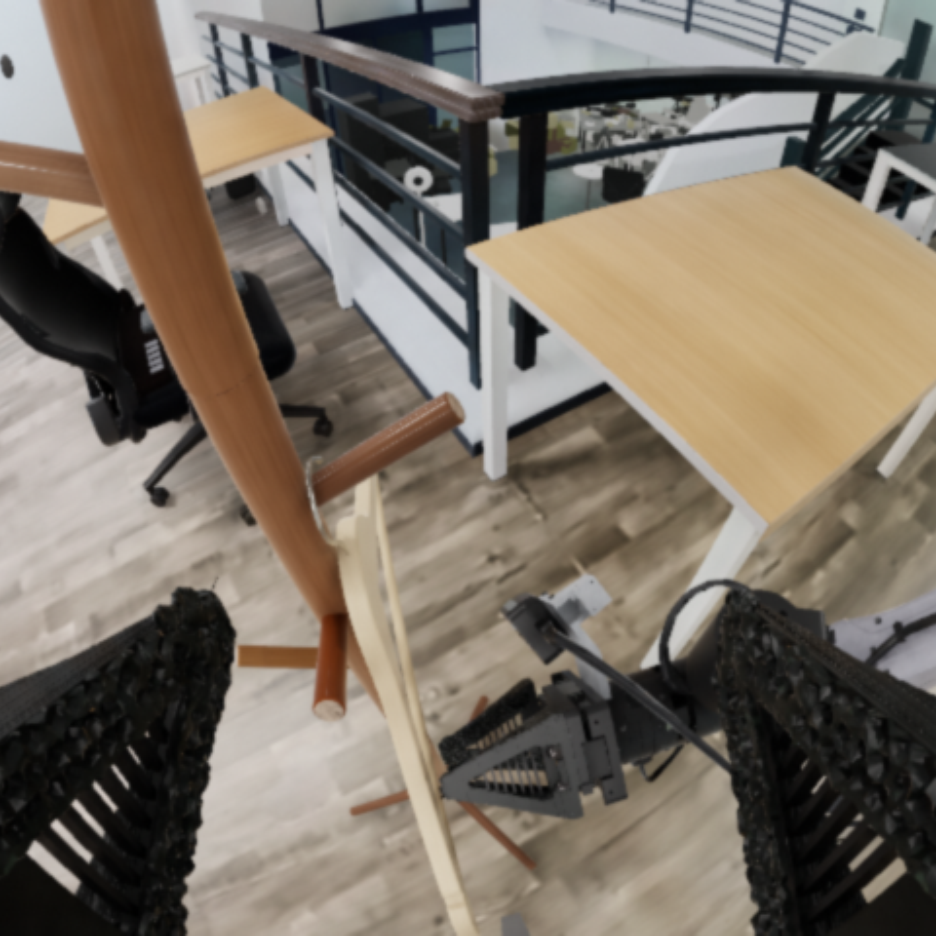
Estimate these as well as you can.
In the plane normal to the approach direction, the tool must move to align with the light wooden clothes hanger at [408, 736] by 0.045 meters left and 0.225 meters down.
In the wrist view, the vertical jog that puts the tool tip in line with the brown wooden coat rack at [176, 242] is 0.059 meters up.
In the eye-in-hand camera, the up/down gap between the gripper's aim and the spot at pixel [65, 153] is 0.095 meters up.
